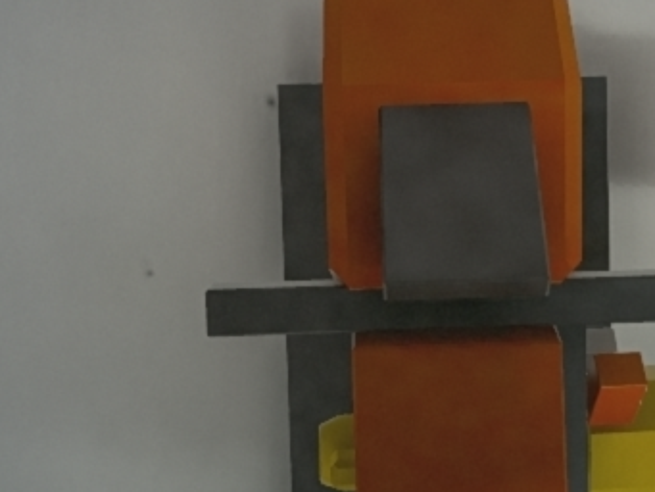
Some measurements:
[INFO] farther one between pixel <475, 191> and pixel <329, 435>: pixel <329, 435>
[INFO] distance from camera to pixel <625, 220> (centimetres): 19.9
[INFO] pixel <102, 312> camera depth (centimetres): 20.5
[INFO] range to pixel <127, 404> (centimetres): 20.7
[INFO] pixel <83, 256> distance to camera (centimetres): 20.4
[INFO] line length pixel <143, 356> to pixel <475, 191> (centimetres): 11.3
